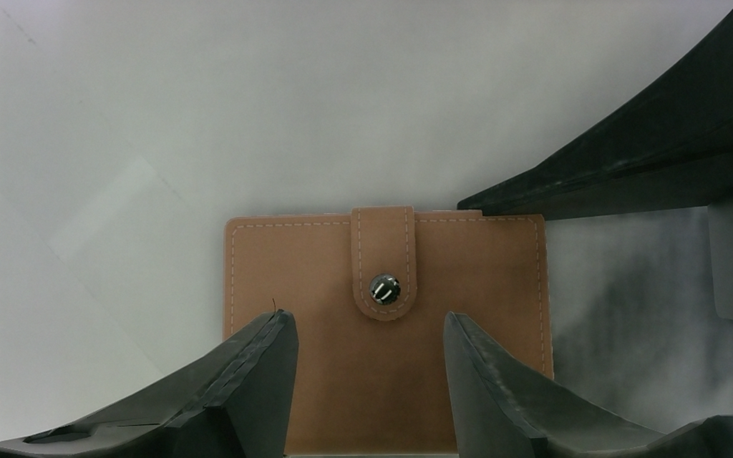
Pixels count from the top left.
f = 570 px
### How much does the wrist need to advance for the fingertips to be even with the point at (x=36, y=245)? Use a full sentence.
For the fingertips to be even with the point at (x=36, y=245), the arm must advance 5.7 centimeters.

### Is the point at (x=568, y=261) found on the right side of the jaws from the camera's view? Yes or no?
yes

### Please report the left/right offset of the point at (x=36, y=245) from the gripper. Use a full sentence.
The lateral move that lines the hand up with the point at (x=36, y=245) is 12.6 centimeters left.

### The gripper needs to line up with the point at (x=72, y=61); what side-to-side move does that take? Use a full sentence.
Compared with the fingertips, the point at (x=72, y=61) sits off to the side by 11.7 centimeters left.

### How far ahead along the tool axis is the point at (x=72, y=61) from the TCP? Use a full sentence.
Looking down the gripper's axis, the fingertips are behind the point at (x=72, y=61) by 11.5 centimeters.

